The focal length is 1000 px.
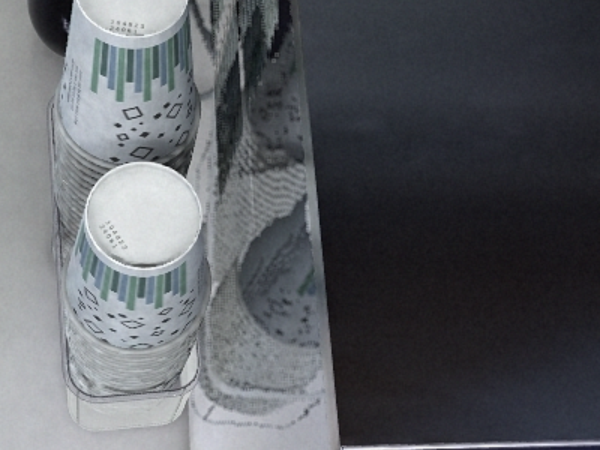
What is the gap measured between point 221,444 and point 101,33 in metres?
0.257

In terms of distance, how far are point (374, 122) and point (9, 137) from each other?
1.730 feet

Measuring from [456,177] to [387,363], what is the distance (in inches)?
3.21

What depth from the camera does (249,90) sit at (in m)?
0.526

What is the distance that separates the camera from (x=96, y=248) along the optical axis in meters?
0.487

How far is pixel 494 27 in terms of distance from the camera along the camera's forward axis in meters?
0.419

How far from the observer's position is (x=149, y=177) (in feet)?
1.680

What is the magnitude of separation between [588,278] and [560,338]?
28mm

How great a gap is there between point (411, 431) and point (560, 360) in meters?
0.064

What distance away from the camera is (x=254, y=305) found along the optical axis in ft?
1.646

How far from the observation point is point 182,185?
0.514m

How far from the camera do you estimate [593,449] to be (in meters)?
0.352

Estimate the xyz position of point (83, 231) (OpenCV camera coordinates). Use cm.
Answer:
(-11.0, 0.3, 50.0)

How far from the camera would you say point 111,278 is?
0.502 metres

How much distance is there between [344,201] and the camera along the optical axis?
371 millimetres

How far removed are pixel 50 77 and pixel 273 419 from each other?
1.696 feet

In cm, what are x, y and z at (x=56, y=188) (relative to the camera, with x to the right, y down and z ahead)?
(-16.9, -2.6, 68.6)

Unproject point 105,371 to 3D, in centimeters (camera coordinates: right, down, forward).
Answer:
(-12.5, 9.4, 63.4)
